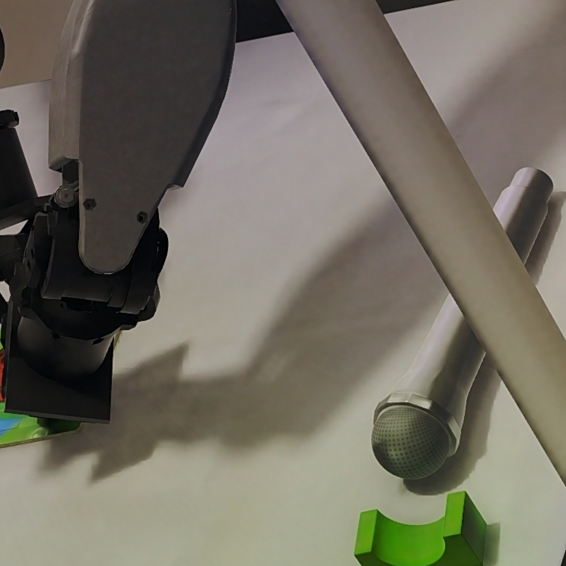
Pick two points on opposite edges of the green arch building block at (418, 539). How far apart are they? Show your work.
Real size ≈ 7.1 cm
Opposite edges: (353, 552), (486, 526)
Size in pixels = √((486 - 353)² + (552 - 526)²) = 136 px
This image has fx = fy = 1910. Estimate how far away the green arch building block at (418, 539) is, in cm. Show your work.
Distance from the camera = focal length × real size / size in pixels = 1910 × 7.1 / 136 = 99.7 cm
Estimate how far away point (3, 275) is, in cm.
129.4
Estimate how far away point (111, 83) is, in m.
1.045
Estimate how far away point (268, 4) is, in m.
1.601
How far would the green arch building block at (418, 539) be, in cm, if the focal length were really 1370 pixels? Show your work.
Distance from the camera = focal length × real size / size in pixels = 1370 × 7.1 / 136 = 71.5 cm
